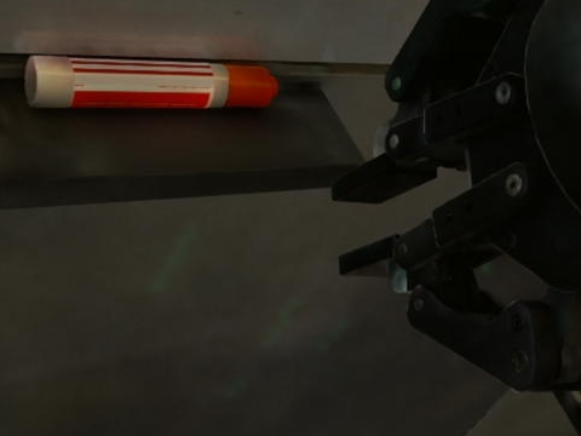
(1) I'm curious how wide the red marker @ (80, 81) is. (in millimetres)
Solution: 23
(2) how big is the red marker @ (80, 81) lengthwise
(in millimetres)
Solution: 98
(3) If I'm looking through this camera, how far away is the red marker @ (80, 81) in millimetres?
Solution: 416
